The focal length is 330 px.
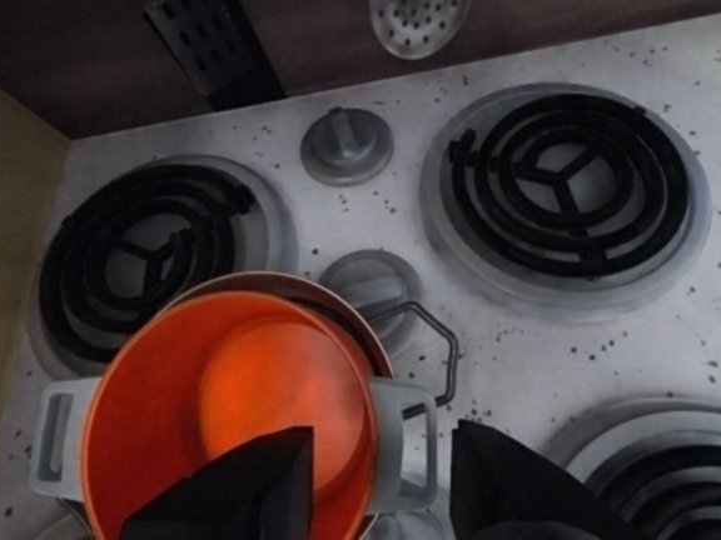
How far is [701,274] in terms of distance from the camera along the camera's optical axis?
0.441 ft

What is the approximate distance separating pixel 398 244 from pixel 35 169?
0.216m

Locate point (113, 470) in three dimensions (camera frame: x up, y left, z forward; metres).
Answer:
(-0.061, 0.074, 0.109)

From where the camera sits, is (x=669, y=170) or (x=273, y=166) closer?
(x=669, y=170)

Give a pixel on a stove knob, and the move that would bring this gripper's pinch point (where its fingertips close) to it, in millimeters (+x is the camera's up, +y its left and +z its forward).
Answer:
(357, 141), offset (123, 8, 91)

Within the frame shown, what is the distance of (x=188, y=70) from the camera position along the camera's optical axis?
0.164m

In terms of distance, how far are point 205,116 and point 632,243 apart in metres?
0.252

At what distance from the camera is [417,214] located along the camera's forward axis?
0.171 m

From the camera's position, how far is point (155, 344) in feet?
0.374

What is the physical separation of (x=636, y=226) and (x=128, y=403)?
20.0 cm

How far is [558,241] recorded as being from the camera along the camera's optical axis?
13.3 centimetres

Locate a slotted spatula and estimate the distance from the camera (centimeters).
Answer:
(217,36), 15.8 centimeters

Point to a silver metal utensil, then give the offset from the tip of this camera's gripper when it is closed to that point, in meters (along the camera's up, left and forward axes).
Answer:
(407, 50), offset (0.168, -0.018, 0.081)

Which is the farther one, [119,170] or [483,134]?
[119,170]

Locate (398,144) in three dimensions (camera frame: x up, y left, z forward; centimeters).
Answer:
(7.2, -2.3, 19.0)

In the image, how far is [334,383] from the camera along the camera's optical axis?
13.3 centimetres

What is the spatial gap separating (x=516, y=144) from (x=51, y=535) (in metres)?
0.248

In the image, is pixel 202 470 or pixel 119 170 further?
pixel 119 170

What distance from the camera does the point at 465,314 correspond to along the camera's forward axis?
14.8 cm

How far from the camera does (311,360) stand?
0.136 m
